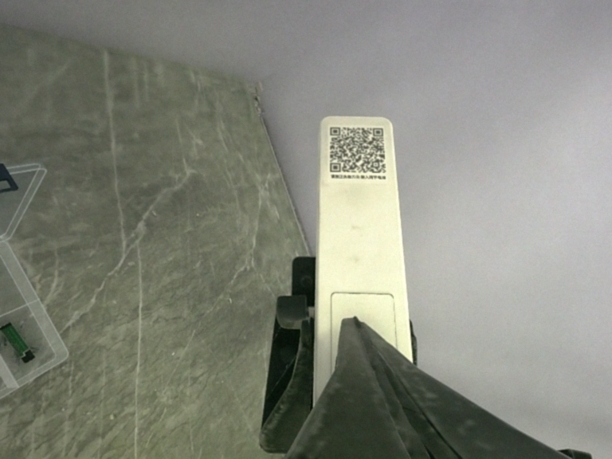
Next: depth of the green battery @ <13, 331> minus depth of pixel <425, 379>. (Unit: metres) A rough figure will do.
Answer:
0.28 metres
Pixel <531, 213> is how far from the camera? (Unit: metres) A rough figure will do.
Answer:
0.62 metres
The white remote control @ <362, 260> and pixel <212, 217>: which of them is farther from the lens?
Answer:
pixel <212, 217>
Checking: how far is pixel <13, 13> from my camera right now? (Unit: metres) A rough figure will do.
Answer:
0.42 metres
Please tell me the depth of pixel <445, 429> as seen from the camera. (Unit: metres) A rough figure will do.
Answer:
0.05 metres
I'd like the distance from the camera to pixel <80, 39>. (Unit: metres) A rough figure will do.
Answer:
0.50 metres
